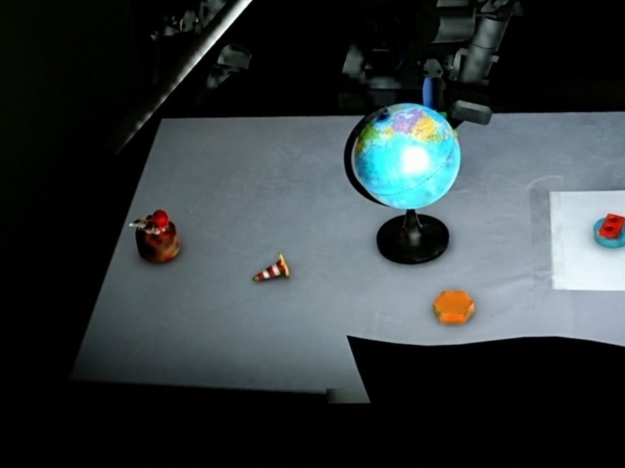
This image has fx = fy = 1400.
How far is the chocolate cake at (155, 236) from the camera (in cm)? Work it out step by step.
True size: about 6.7 cm
Edges: (148, 215), (164, 260)
Size in the image = sqrt((164 - 148)^2 + (260 - 215)^2) = 48 px
Distance from the camera = focal length * true size / size in the image = 1400 * 6.7 / 48 = 195.4 cm
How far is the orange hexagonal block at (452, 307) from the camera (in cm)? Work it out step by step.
True size: about 5.1 cm
Edges: (433, 307), (473, 307)
Size in the image = 473 - 433 = 40 px
Distance from the camera = focal length * true size / size in the image = 1400 * 5.1 / 40 = 178.5 cm
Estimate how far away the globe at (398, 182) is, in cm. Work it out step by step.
True size: about 13.8 cm
Edges: (346, 176), (448, 189)
Size in the image = sqrt((448 - 346)^2 + (189 - 176)^2) = 103 px
Distance from the camera = focal length * true size / size in the image = 1400 * 13.8 / 103 = 187.6 cm
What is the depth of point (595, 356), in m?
1.526
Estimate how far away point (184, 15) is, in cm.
187.8
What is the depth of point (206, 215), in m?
2.015
